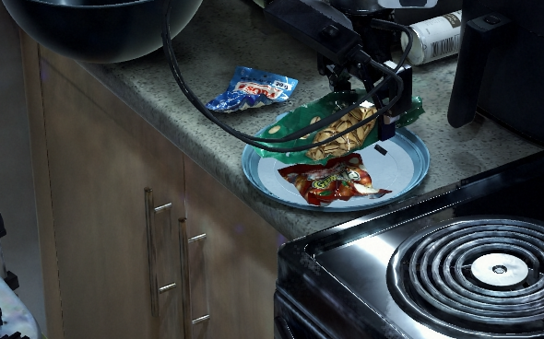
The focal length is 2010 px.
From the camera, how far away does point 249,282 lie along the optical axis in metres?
2.499

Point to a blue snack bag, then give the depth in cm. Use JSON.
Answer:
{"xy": [248, 93], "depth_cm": 251.8}

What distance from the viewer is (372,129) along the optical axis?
92.35 inches

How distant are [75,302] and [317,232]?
96.6 cm

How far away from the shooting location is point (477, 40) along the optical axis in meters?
2.342

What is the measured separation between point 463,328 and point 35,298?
1266 millimetres

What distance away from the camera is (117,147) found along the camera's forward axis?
8.937ft

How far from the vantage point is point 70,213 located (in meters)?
2.946

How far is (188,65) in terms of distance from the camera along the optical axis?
2599 millimetres

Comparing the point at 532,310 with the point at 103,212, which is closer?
the point at 532,310

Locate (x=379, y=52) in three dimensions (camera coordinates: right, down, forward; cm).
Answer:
(12.2, -13.3, 228.9)

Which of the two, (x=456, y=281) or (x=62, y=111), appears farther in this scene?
(x=62, y=111)

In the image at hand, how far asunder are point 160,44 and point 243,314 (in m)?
0.362

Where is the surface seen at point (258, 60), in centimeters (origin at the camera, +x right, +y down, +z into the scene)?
(-1.7, -14.2, 260.8)

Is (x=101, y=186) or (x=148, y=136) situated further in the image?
(x=101, y=186)

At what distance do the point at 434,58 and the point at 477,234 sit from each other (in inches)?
19.28

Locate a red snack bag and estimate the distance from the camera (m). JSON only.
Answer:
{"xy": [320, 181], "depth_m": 2.296}

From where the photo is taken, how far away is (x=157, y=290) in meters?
2.680

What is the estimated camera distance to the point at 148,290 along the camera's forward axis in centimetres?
278.3
